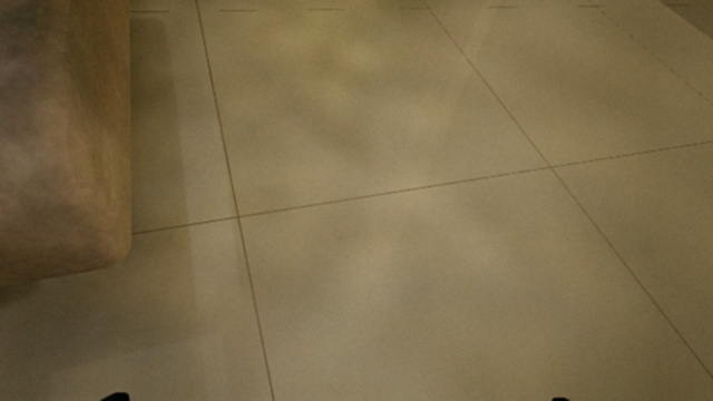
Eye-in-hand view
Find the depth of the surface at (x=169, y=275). Its depth is about 57.7 cm.
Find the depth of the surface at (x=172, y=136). Its depth is about 73.3 cm.
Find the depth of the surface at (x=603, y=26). Its depth is about 127.5 cm.
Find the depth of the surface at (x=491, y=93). Its depth is about 96.6 cm.
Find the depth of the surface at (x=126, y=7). Its depth is about 54.8 cm.
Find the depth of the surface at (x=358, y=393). Its depth is about 52.1 cm.
